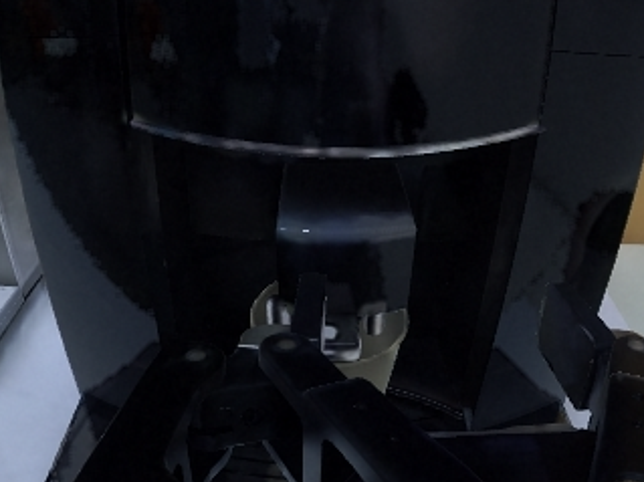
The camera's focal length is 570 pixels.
1. Does the surface at (122, 204) appear deeper in the image than the surface at (43, 355)?
Options: No | Yes
No
2. Along the viewing direction, how far away is the surface at (3, 468)?
Options: 13.7 cm | 29.0 cm
29.0 cm
3. What is the distance between the camera and the surface at (122, 323)?
Options: 24.9 cm | 47.5 cm
24.9 cm
